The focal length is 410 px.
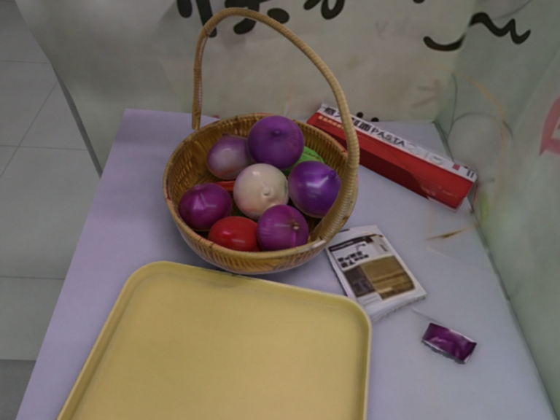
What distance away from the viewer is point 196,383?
457 millimetres

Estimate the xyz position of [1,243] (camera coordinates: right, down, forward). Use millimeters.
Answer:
(-956, 117, 1400)

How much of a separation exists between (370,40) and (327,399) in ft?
1.718

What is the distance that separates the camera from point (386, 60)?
0.667 metres

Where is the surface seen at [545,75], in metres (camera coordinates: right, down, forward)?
(0.301, -0.153, 0.462)

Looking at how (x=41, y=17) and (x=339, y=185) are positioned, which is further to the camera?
(x=41, y=17)

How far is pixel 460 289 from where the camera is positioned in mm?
553

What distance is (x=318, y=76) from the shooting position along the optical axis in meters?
0.679

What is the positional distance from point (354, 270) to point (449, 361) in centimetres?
15.7

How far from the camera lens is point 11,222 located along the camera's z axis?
1.455 metres

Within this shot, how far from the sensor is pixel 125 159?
666 mm

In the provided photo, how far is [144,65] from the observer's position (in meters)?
0.651

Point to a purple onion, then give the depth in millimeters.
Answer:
(283, 146), 546 millimeters

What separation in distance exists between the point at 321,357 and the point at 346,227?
201mm

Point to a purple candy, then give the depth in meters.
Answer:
(463, 351), 0.492 meters

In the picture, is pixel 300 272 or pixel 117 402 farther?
pixel 300 272

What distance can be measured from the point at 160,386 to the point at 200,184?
0.254 meters

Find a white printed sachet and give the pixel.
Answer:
(364, 255)

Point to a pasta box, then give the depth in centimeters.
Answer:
[448,176], 63.5 centimeters

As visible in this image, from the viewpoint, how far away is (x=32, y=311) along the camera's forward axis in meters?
1.259

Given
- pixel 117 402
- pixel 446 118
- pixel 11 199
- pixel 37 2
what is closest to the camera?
pixel 117 402
